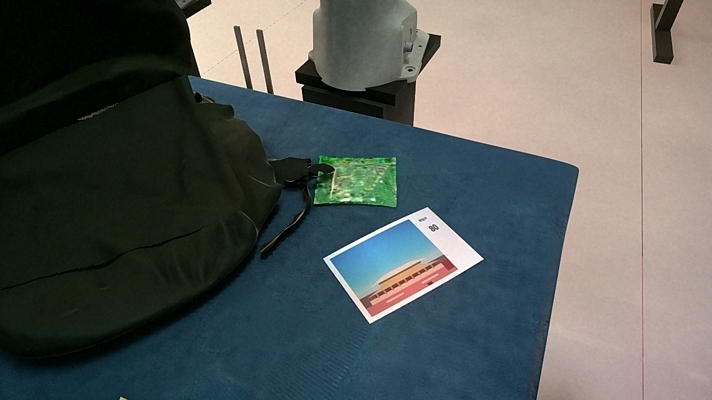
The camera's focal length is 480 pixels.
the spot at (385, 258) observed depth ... 49.7 centimeters.
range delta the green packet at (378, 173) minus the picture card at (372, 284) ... 11.2 centimeters.
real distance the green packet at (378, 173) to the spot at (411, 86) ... 27.5 centimeters.
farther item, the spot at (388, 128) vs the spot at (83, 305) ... The spot at (388, 128).
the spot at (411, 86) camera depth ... 80.1 centimeters.
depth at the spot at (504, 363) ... 41.3 centimeters.
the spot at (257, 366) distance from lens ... 41.9 centimeters.
